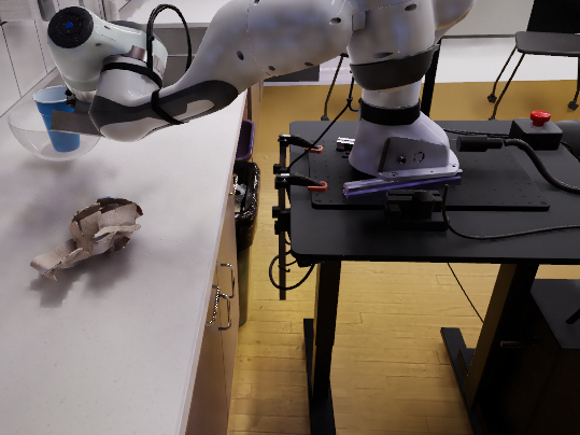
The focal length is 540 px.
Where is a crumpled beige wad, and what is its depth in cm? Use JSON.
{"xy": [119, 215], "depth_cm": 85.1}
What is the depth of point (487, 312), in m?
1.44
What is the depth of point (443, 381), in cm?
172.9
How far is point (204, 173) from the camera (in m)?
1.12
